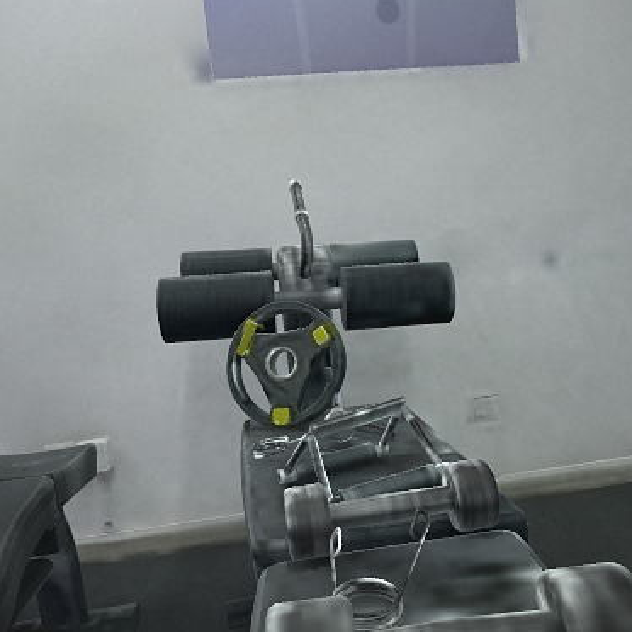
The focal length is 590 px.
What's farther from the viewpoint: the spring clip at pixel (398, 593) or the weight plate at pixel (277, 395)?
weight plate
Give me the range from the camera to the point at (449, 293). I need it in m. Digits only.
1.28
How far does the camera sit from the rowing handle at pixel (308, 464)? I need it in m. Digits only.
0.86
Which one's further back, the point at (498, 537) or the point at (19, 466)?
point at (19, 466)
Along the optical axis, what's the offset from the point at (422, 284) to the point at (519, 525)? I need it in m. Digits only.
-0.60
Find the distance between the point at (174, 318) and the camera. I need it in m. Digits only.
1.25
